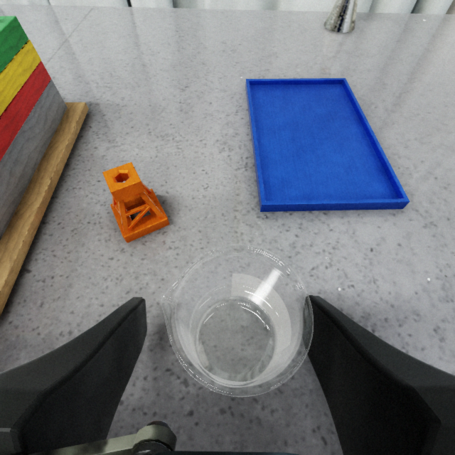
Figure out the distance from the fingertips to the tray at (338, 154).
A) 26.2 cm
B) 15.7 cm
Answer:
B
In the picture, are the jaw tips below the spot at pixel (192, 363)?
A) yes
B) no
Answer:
B
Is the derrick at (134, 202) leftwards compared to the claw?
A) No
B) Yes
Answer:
B
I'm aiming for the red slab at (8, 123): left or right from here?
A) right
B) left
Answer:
B
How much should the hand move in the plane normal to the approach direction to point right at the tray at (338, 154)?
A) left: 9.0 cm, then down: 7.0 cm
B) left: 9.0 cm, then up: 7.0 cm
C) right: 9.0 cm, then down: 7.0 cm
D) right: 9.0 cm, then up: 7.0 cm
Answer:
D
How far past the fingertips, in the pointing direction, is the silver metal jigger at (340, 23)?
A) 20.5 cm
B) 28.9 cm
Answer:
B
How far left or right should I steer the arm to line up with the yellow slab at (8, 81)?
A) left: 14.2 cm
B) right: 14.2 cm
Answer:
A
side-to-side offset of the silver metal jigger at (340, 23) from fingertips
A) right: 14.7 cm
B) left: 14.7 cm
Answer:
A
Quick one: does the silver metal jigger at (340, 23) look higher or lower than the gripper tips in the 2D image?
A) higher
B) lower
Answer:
A
